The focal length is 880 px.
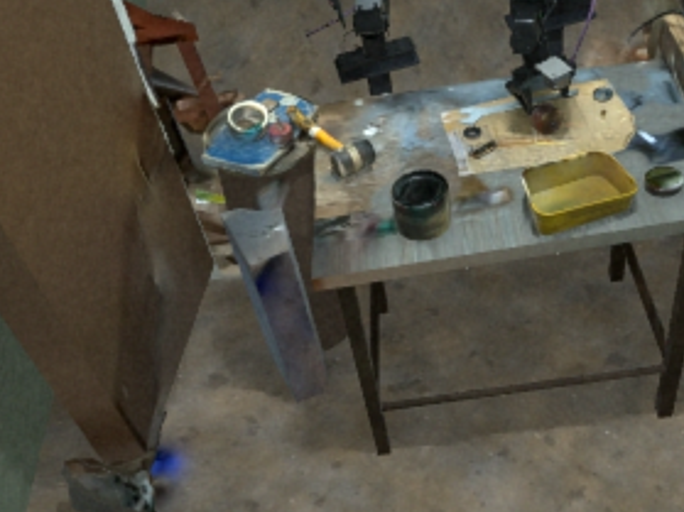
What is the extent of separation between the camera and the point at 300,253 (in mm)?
2374

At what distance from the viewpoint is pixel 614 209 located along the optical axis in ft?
5.922

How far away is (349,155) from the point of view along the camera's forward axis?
1999mm

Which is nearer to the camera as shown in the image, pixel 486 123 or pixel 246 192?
pixel 486 123

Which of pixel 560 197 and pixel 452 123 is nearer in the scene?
pixel 560 197

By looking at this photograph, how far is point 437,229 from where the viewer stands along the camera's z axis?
184.2cm

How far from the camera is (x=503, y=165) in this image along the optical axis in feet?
6.489

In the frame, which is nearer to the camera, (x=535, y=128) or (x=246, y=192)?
(x=535, y=128)

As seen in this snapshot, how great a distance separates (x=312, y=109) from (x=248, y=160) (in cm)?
23.3

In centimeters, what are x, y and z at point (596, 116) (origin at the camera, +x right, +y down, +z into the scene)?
(57.6, -31.4, 204.1)

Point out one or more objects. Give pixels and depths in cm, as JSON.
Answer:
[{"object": "black hollow cylinder", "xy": [413, 192], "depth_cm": 188.1}, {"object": "blue rectangular panel", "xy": [261, 162], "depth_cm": 213.8}, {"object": "yellow tray", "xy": [582, 194], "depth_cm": 187.1}, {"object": "tan sheet", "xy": [574, 126], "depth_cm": 203.0}]

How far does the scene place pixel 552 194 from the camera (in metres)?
1.885

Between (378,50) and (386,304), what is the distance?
0.806m

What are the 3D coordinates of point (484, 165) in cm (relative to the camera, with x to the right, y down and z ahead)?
(31.6, -20.1, 198.9)

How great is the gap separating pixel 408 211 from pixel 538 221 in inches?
10.26

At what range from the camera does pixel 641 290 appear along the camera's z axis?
2.377m

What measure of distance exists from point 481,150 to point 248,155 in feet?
1.848

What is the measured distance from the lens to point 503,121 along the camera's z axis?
2085 millimetres
